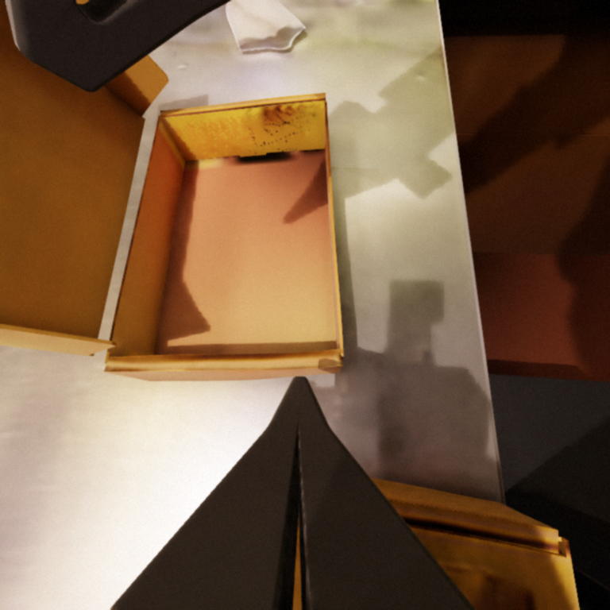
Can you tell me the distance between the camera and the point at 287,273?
20.1cm

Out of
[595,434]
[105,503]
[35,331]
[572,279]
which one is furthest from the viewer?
[572,279]

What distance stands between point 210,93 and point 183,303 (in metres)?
0.212

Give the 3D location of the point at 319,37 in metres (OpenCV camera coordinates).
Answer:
(0.015, -0.269, 0.292)

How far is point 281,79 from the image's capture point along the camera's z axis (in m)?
0.275

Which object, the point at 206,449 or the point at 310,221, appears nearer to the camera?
the point at 206,449

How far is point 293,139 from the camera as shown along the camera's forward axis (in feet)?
0.738

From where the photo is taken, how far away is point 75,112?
0.165 m

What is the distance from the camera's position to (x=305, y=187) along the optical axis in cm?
22.4

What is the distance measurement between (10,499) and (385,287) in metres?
0.259

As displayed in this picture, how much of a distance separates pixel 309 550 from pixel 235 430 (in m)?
0.145

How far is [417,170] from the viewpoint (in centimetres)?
23.0

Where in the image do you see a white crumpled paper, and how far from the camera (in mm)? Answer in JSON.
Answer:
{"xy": [249, 29], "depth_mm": 281}

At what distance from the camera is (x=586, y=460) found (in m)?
0.579

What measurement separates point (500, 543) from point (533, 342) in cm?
101.1

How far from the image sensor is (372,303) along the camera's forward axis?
7.68 inches

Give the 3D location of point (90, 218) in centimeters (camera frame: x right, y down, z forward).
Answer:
(-11.9, -4.8, 16.1)

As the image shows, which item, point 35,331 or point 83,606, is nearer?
point 35,331
